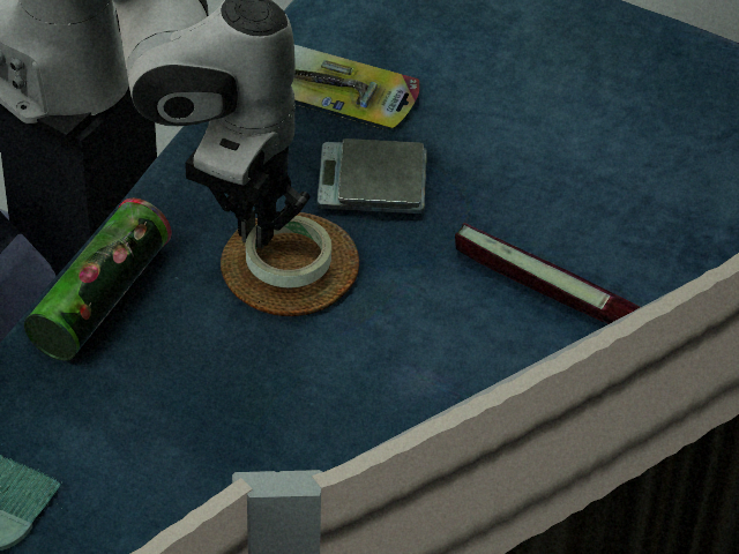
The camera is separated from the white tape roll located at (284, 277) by 276 centimeters.
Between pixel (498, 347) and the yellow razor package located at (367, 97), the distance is 41 centimeters.
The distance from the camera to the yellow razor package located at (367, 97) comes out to 298 centimeters.
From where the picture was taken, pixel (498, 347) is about 274 centimeters away.
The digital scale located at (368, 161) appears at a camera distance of 291 centimeters.
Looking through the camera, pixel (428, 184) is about 291 centimeters away.
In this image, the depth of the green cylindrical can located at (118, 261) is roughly 273 centimeters.
